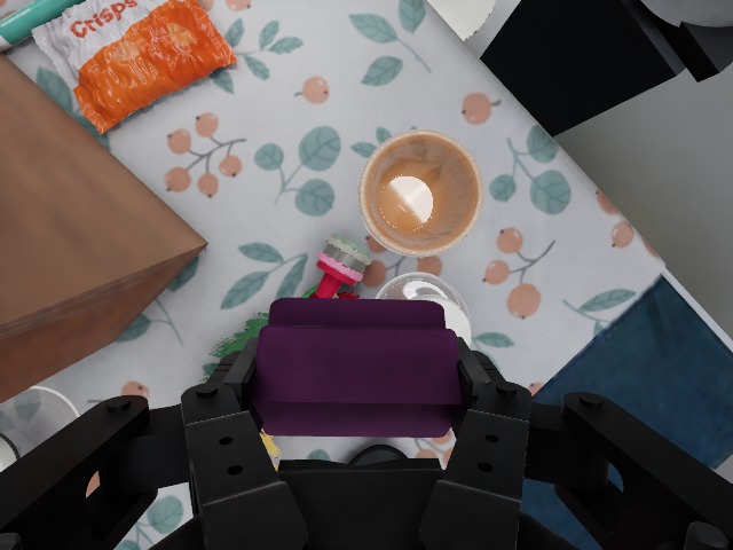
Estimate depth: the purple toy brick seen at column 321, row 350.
About 13.0 centimetres.
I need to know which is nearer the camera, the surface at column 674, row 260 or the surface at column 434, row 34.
The surface at column 434, row 34.
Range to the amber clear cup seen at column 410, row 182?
About 33.9 centimetres.
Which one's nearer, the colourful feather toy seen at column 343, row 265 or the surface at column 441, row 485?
The surface at column 441, row 485.
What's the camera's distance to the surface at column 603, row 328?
About 37.1 centimetres.
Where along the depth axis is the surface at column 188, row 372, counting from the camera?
About 36.4 centimetres.
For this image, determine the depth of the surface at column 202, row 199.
About 35.3 centimetres.
